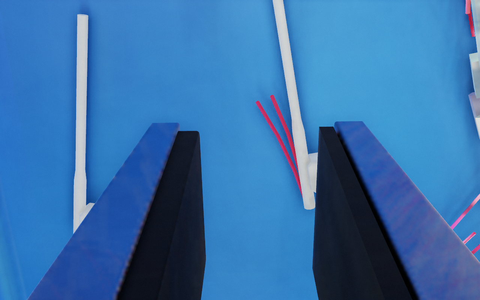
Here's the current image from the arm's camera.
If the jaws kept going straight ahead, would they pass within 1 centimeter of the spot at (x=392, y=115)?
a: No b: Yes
a
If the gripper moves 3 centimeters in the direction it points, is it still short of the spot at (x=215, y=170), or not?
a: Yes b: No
a
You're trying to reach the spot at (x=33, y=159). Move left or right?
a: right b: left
b
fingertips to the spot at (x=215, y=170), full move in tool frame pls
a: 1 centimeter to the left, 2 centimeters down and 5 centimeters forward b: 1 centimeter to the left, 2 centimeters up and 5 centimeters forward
a
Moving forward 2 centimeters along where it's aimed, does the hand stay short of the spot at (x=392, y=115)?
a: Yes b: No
a
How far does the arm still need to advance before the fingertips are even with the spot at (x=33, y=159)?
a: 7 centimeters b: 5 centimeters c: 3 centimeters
b
